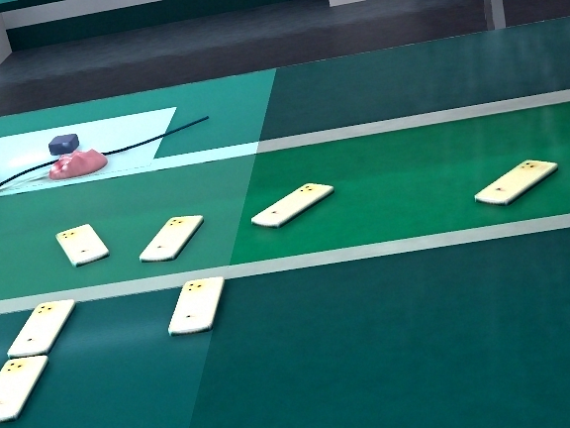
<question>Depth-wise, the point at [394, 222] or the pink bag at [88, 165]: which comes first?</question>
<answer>Pretty sure it's the point at [394, 222].</answer>
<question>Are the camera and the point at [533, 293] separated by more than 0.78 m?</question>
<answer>yes</answer>
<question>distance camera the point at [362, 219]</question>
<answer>Estimated at 1.55 m.</answer>
